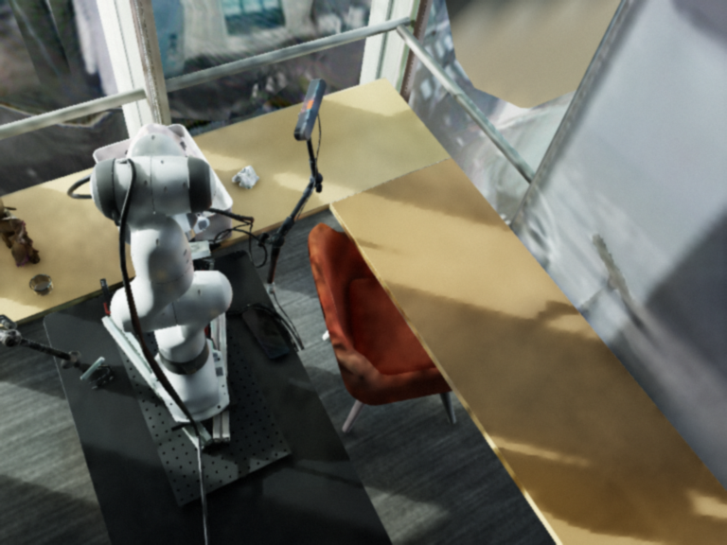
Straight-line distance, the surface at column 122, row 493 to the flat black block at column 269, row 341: 0.53 meters.
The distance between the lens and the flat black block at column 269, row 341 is 1.87 meters.
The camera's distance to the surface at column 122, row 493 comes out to 1.62 meters.
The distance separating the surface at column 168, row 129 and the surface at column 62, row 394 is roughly 1.13 meters.
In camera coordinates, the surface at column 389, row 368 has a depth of 2.24 meters.
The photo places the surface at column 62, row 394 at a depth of 2.51 meters.
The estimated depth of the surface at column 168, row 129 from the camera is 2.08 meters.
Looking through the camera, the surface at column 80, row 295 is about 1.91 meters away.
